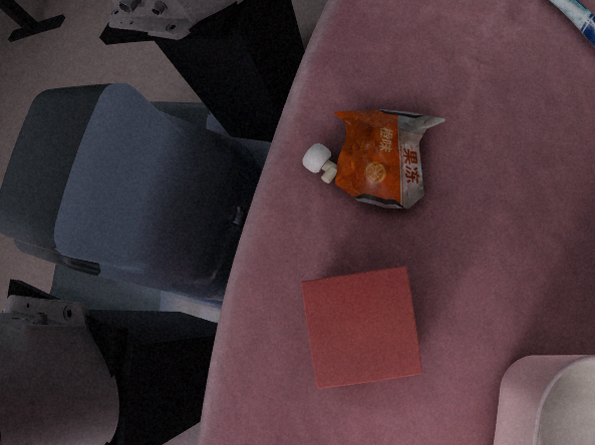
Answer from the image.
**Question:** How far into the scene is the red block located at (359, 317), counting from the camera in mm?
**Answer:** 234mm

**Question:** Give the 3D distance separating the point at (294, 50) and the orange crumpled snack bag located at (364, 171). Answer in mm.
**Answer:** 386mm

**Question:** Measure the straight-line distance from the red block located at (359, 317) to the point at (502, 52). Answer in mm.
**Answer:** 317mm

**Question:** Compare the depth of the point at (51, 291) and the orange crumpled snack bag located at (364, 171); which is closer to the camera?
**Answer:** the orange crumpled snack bag located at (364, 171)

